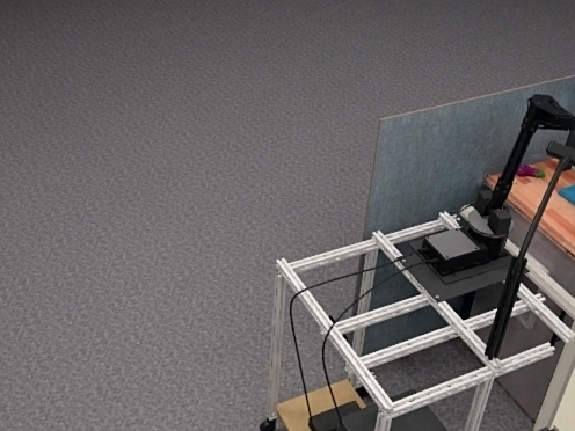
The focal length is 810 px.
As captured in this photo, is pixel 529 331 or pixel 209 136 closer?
pixel 529 331

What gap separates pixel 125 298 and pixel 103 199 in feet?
1.764

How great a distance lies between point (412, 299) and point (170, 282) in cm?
107.5

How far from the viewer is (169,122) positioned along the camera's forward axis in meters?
3.426

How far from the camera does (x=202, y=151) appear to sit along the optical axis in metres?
3.264

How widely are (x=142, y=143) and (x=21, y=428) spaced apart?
142.3 cm

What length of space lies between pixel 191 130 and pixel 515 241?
65.27 inches

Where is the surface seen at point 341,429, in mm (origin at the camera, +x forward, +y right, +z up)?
(1808, 119, -474)

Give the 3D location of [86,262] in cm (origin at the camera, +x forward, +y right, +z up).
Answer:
(269.4, -66.7, -15.6)

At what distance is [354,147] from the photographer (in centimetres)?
334.8

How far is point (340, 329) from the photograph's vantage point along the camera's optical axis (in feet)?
5.590

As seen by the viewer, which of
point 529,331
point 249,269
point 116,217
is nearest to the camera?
point 529,331

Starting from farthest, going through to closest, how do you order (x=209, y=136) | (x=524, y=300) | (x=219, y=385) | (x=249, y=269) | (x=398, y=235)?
(x=209, y=136) → (x=249, y=269) → (x=219, y=385) → (x=398, y=235) → (x=524, y=300)

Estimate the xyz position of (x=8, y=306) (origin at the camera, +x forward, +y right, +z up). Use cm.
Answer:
(251.2, -86.2, -28.1)

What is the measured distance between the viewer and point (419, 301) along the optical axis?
1782mm

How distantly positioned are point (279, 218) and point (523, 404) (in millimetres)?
1091

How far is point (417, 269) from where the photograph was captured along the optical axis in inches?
72.15

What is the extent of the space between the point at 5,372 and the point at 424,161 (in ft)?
4.298

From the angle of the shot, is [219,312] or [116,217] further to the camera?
[116,217]

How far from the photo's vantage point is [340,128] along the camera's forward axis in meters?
3.466

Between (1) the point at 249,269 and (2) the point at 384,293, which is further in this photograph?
(1) the point at 249,269

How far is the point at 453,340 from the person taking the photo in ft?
8.222

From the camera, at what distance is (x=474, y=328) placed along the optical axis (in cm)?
174.5
